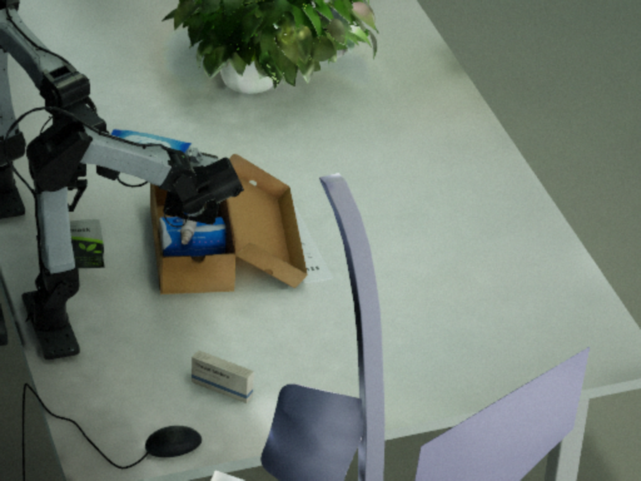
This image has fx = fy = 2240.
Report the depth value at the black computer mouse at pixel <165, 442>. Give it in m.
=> around 4.02 m
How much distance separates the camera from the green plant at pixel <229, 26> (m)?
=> around 4.79 m
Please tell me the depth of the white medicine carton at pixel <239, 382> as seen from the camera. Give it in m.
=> around 4.13 m
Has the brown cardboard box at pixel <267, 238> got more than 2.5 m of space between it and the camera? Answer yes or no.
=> yes
